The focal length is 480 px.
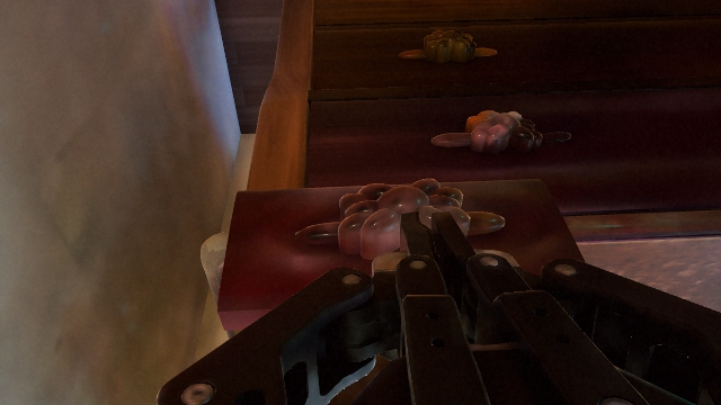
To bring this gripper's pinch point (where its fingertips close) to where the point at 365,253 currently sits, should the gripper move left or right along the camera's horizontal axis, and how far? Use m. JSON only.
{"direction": "left", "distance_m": 0.021}

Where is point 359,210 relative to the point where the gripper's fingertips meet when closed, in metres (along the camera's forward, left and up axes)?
(0.063, 0.024, 0.009)

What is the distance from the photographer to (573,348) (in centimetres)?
8.9

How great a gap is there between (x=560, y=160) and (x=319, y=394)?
1.236 ft

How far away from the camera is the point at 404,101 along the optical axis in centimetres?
50.1

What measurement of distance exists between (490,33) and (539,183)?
480 mm

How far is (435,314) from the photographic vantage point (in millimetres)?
100

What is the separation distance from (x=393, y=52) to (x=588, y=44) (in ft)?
0.896

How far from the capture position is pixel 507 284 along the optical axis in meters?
0.118

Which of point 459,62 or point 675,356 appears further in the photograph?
point 459,62

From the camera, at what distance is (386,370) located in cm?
9.6

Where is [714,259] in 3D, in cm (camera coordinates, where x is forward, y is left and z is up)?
(37.4, -27.6, -4.4)

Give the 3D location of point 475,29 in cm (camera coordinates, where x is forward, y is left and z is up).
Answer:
(70.2, -16.9, 25.4)

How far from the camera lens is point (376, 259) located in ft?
0.469

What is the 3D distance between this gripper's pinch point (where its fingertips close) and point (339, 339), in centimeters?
6.1

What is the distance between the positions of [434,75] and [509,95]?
0.395ft

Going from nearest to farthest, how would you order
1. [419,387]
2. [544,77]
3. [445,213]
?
[419,387]
[445,213]
[544,77]

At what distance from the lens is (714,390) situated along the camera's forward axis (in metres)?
0.092

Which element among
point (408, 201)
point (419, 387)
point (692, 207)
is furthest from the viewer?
point (692, 207)

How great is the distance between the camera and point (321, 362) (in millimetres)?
123

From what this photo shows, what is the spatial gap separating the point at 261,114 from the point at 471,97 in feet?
0.723

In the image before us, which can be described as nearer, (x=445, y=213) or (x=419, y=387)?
(x=419, y=387)

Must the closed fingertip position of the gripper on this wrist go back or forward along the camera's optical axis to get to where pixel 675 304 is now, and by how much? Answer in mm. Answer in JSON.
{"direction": "back", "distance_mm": 66}

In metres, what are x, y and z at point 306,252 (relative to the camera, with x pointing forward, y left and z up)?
(0.244, 0.027, -0.026)

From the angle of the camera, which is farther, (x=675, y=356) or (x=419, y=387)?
(x=675, y=356)

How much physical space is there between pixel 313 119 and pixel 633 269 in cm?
31.1

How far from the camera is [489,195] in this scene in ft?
0.903
